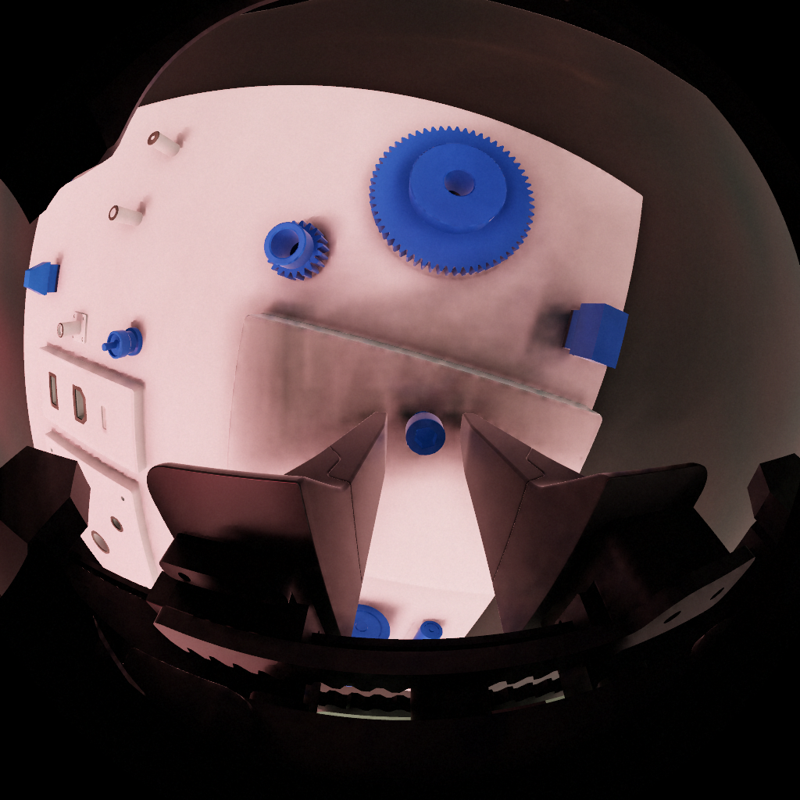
How far is the large blue gear located at 457,229 from where the picture was taken (centimeters)? Answer: The large blue gear located at 457,229 appears at a camera distance of 9.5 cm.
Is pixel 648,198 still farther away than 8.1 cm along the line the tool tip is pointing? Yes or no? Answer: no
What distance is pixel 733,491 from the robot's fingertips (centimeters)? Answer: From the fingertips, the distance to pixel 733,491 comes to 28.4 cm.
Check whether the large blue gear located at 457,229 lies right of the TCP. Yes or no? Answer: yes
